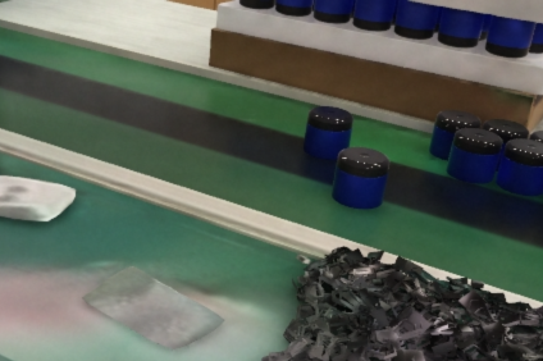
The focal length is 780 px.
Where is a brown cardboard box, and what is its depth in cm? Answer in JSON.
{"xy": [512, 105], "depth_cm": 105.9}
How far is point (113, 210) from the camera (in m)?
0.808
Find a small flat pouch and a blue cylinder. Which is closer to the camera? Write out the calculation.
Small flat pouch: at (151, 318), depth ≈ 62.9 cm
Blue cylinder: at (530, 167), depth ≈ 92.6 cm
Comparison: 62.9 < 92.6
Closer: small flat pouch
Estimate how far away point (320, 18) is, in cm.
118.8
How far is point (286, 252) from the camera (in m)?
0.756
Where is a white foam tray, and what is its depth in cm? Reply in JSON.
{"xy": [479, 65], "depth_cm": 108.2}
